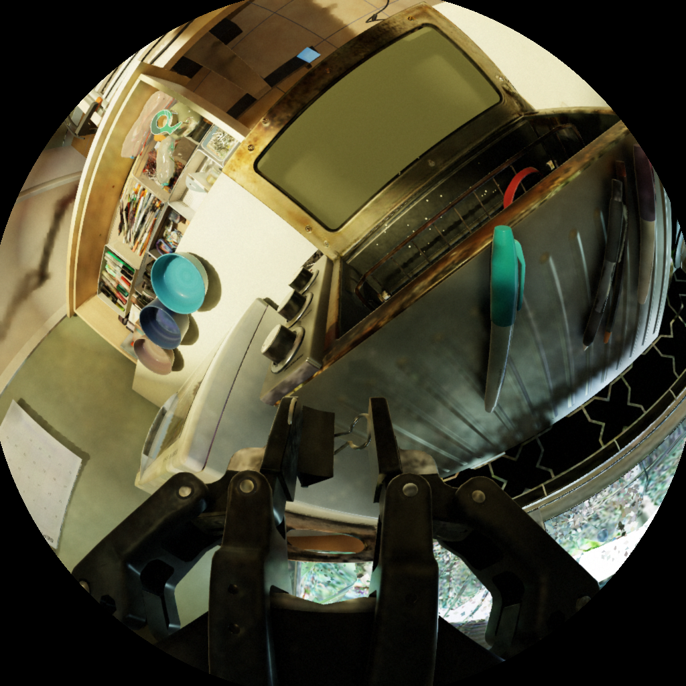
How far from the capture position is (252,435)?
244 millimetres

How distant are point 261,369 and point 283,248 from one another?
0.187 m

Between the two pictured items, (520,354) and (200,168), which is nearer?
(520,354)

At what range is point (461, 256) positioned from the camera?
115mm

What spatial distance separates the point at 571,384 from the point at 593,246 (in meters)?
0.161

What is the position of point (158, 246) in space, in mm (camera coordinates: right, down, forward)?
(-496, -258, 495)

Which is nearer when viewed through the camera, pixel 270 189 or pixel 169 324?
pixel 270 189

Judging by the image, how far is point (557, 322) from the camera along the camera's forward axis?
0.132 m

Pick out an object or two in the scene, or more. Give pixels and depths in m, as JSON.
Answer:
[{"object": "light blue bowl", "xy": [175, 271], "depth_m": 0.363}, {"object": "binder clip", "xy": [320, 423], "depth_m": 0.106}, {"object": "open wooden drawer", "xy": [105, 206], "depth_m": 0.364}, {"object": "dark blue bowl", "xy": [160, 323], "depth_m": 0.435}, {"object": "pouch", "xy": [141, 152], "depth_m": 0.302}]

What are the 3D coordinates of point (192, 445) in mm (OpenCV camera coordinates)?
(-139, 94, 184)

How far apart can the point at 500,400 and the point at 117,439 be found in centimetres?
91.7

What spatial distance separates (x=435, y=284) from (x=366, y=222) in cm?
18.3

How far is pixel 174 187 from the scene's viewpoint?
381 millimetres

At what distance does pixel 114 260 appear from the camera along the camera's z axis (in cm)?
47.8

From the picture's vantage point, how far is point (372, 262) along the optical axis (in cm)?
29.7

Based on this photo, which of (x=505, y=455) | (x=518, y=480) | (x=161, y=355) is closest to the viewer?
(x=518, y=480)

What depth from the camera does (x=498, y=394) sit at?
0.159 meters

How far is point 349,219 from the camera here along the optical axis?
265 millimetres
